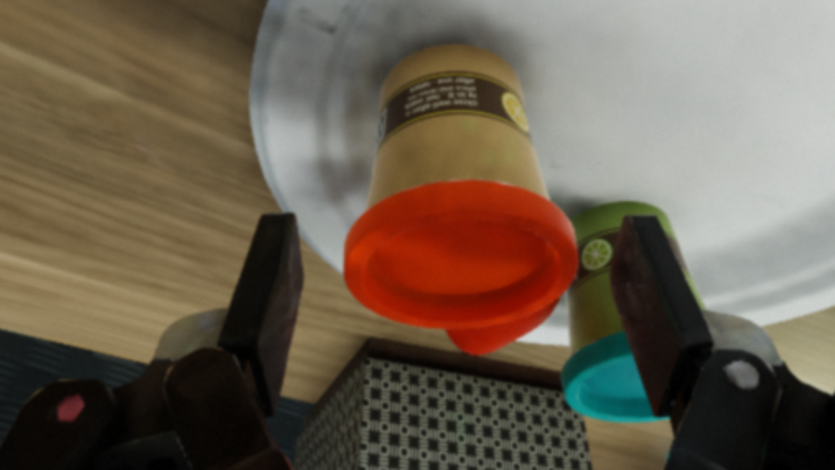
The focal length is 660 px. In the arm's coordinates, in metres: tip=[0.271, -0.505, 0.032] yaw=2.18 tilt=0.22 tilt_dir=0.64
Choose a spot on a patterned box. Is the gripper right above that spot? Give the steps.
Patterned box: at (489, 451)
Spot straight below the gripper: (450, 108)
Gap right in the image ≈ 0.021 m
Gap up in the image ≈ -0.162 m
Image right, in the arm's axes = (cos(yaw), sin(yaw)) = (cos(2.18), sin(2.18)) = (-0.572, 0.820)
Image up, in the arm's axes = (-sin(yaw), cos(yaw)) = (-0.820, -0.572)
Move = gap right · image right + gap up · image up = 0.021 · (-0.572, 0.820) + (-0.162) · (-0.820, -0.572) = (0.121, 0.110) m
New position = tip + move = (0.271, -0.505) + (0.121, 0.110) = (0.392, -0.395) m
Length of the move = √(0.121² + 0.110²) = 0.164 m
Lined up (within 0.02 m)? 0.164 ≥ 0.02, so no
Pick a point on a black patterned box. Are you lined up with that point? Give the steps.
Black patterned box: at (526, 373)
Spot straight below the gripper: (450, 108)
Gap right in the image ≈ 0.042 m
Gap up in the image ≈ -0.173 m
Image right, in the arm's axes = (cos(yaw), sin(yaw)) = (cos(2.18), sin(2.18)) = (-0.572, 0.820)
Image up, in the arm's axes = (-sin(yaw), cos(yaw)) = (-0.820, -0.572)
Move = gap right · image right + gap up · image up = 0.042 · (-0.572, 0.820) + (-0.173) · (-0.820, -0.572) = (0.118, 0.133) m
New position = tip + move = (0.271, -0.505) + (0.118, 0.133) = (0.389, -0.372) m
Length of the move = √(0.118² + 0.133²) = 0.178 m
Lined up (within 0.02 m)? 0.178 ≥ 0.02, so no
